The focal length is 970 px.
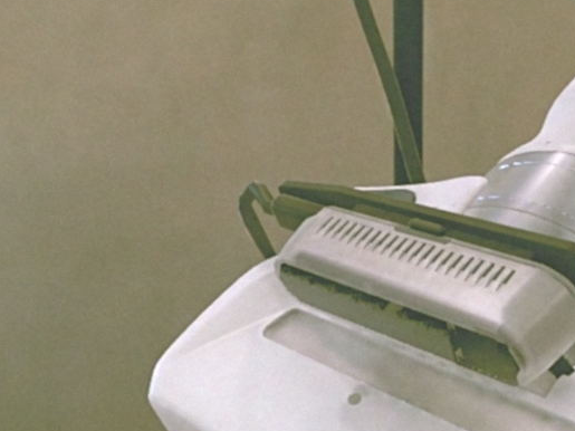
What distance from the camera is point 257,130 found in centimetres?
78.7

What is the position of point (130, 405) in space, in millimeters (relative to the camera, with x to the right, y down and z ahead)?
(-137, 166, 837)

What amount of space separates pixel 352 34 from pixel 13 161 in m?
0.286

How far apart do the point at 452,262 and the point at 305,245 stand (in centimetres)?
4.6

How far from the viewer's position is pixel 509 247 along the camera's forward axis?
0.827 feet

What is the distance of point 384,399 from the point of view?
0.958 ft

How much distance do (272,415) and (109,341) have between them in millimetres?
535

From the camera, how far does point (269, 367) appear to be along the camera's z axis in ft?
1.044

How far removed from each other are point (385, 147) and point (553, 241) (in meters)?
0.577

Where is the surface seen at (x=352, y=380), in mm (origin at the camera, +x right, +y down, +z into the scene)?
(20, 51, 302)

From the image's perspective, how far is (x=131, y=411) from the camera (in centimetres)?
83.9

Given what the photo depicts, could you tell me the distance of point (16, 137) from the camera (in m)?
0.746

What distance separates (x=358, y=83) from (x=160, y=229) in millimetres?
200

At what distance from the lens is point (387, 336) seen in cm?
26.5

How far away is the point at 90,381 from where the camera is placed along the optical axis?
0.822m

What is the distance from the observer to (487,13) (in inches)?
31.48

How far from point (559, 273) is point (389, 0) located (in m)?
0.563

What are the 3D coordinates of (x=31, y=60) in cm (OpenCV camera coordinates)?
(-19.5, -11.8, 73.1)
